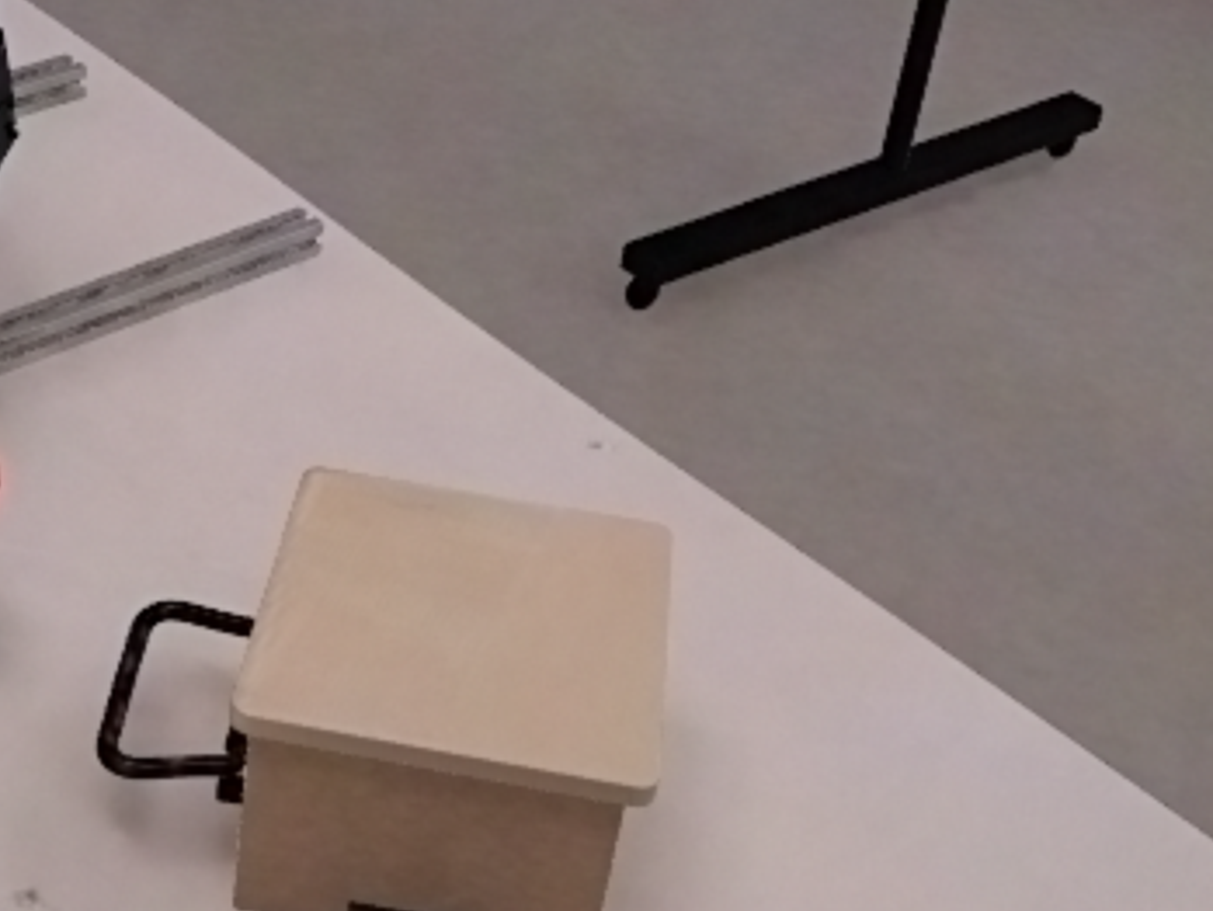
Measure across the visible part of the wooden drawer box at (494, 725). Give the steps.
Physical size ≈ 14.8 cm
Endpoints: (237, 682), (659, 753)
Apparent size = √((659 - 237)² + (753 - 682)²) = 428 px
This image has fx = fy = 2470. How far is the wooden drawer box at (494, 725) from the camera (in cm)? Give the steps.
Depth = focal length × physical size / apparent size = 2470 × 14.8 / 428 = 85.4 cm
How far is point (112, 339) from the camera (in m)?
1.228
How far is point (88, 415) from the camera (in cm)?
117.1
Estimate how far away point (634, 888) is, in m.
0.944
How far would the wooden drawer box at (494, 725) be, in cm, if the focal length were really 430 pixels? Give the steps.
Depth = focal length × physical size / apparent size = 430 × 14.8 / 428 = 14.9 cm
